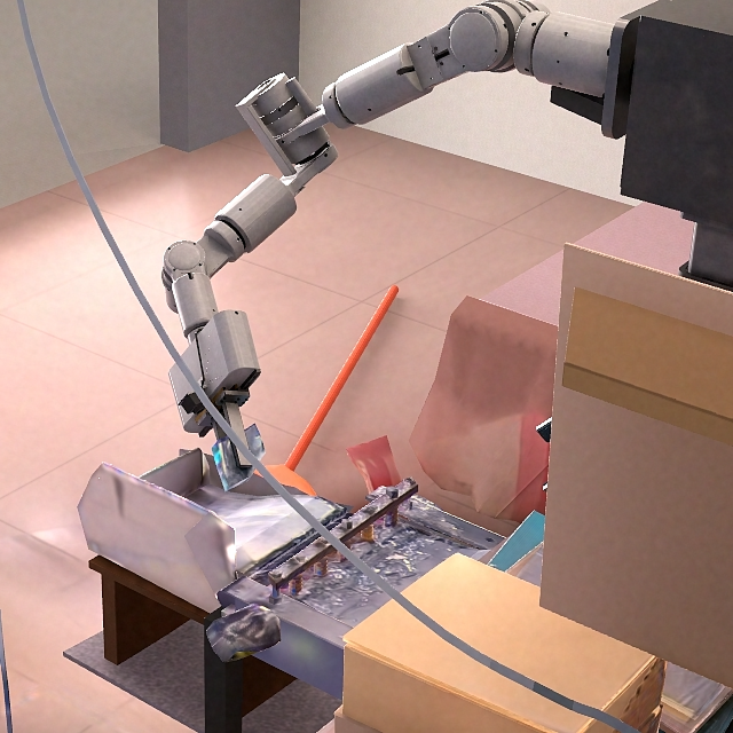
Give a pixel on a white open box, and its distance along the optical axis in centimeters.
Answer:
(172, 533), 217.0 centimeters

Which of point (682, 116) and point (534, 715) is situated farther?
point (682, 116)

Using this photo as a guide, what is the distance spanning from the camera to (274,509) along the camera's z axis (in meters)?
2.29

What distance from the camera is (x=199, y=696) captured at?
2.29 metres

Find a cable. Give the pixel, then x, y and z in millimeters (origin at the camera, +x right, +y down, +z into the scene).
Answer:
(577,707), at (186, 300, 1543)

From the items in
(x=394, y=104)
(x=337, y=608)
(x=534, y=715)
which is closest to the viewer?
(x=534, y=715)

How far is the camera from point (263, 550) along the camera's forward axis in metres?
2.18

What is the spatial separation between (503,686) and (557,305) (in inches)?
63.81

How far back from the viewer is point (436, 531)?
88.28 inches

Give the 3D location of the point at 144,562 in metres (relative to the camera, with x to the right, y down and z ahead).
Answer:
(-0.282, 0.250, 2.231)

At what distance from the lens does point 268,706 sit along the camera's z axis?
7.482ft

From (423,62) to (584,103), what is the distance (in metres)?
0.22

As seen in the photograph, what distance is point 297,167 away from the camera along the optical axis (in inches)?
98.03

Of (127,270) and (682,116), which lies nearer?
(127,270)

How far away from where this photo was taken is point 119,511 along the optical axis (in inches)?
87.46

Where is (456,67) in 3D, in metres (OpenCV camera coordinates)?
(0.118, -0.392, 2.294)

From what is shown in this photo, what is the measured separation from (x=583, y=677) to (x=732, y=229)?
2.310 ft

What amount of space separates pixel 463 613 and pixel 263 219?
0.83 meters

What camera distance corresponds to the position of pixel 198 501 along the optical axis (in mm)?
2383
